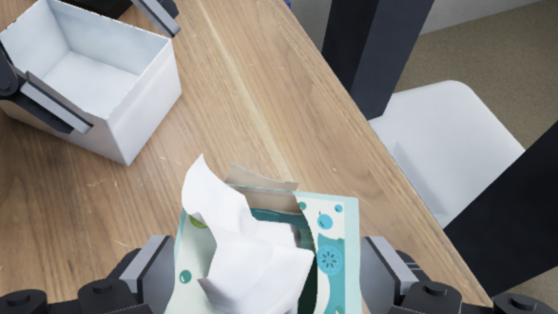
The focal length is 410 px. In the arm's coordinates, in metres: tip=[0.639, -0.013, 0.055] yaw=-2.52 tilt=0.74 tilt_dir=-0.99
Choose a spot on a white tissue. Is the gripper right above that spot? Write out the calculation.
White tissue: pixel (243, 290)
Spot straight below the gripper: (261, 306)
Gap right in the image ≈ -0.009 m
Gap up in the image ≈ 0.003 m
Image right, in the arm's axes = (cos(yaw), sin(yaw)) = (cos(-2.52), sin(-2.52)) = (-0.813, -0.582)
Image up, in the arm's axes = (-sin(yaw), cos(yaw)) = (0.582, -0.813)
Move = gap right · image right + gap up · image up = -0.009 · (-0.813, -0.582) + 0.003 · (0.582, -0.813) = (0.009, 0.003) m
New position = tip + move = (0.639, -0.013) + (0.009, 0.003) = (0.648, -0.010) m
Length of the move = √(0.009² + 0.003²) = 0.009 m
Lined up (within 0.02 m)? 0.009 < 0.02, so yes
